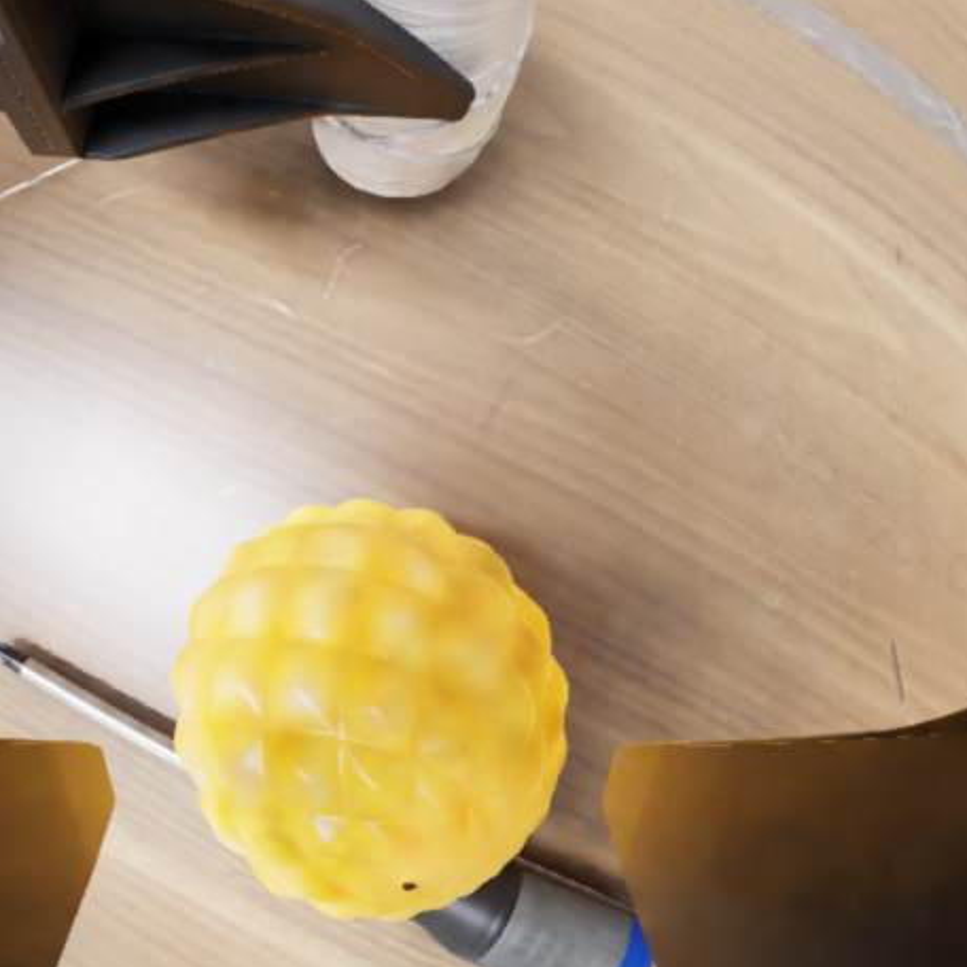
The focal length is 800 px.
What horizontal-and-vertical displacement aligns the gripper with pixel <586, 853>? 6.7 cm to the right / 10.7 cm down
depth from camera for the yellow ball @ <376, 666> 13.9 cm
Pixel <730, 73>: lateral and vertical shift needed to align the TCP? 12.0 cm to the right / 11.8 cm up
